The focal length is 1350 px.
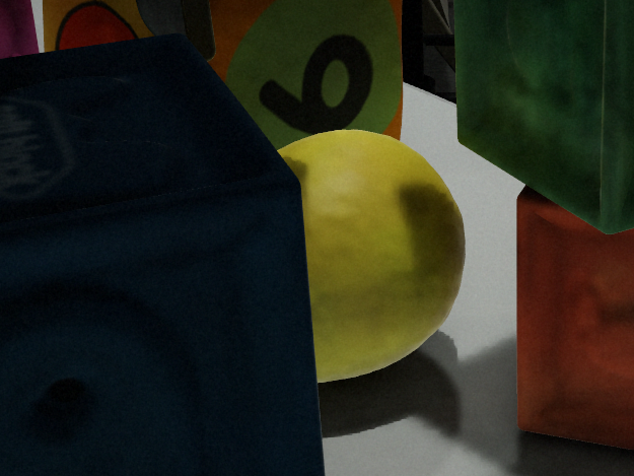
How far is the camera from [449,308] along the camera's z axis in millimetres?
292

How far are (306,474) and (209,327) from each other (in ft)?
0.07

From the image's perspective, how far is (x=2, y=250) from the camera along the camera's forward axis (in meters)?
0.13

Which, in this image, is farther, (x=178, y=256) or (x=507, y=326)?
(x=507, y=326)

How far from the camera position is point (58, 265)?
0.13 metres

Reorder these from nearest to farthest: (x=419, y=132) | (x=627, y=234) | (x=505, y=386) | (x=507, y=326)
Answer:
(x=627, y=234)
(x=505, y=386)
(x=507, y=326)
(x=419, y=132)

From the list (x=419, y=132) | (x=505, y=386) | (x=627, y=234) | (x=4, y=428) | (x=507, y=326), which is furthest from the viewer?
(x=419, y=132)

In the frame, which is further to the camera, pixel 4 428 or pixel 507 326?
pixel 507 326

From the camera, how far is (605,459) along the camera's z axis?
0.27 meters

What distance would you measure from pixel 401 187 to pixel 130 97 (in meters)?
0.12

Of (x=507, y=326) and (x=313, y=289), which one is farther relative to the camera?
(x=507, y=326)

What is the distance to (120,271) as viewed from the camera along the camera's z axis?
13.6cm

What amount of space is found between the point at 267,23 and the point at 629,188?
5.61 inches

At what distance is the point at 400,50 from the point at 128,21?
83 mm

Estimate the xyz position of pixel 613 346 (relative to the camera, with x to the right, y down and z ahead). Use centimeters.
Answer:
(5.8, 2.1, 26.3)

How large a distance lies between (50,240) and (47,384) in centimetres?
1.7

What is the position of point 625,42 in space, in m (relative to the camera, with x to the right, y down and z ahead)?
(0.051, -0.032, 0.224)

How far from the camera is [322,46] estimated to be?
14.52 inches

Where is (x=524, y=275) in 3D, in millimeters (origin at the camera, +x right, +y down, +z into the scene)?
(40, 7, 263)

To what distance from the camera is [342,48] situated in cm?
37.4

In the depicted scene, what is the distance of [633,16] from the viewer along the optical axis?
225 mm

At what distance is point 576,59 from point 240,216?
0.393 feet

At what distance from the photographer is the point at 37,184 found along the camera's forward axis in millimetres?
140
